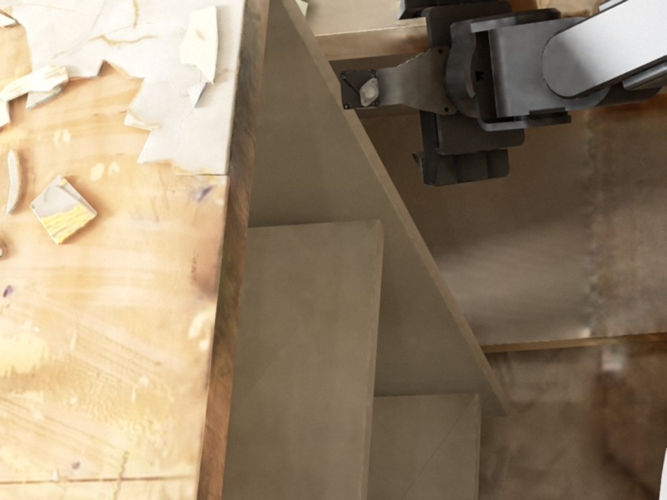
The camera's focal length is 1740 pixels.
[INFO] depth at pixel (381, 10): 136.8 cm
[INFO] Distance (pixel (284, 271), the grey yellow fragment at (68, 209)): 48.8 cm
[INFO] estimated depth of the cream shard at (197, 52): 106.3 cm
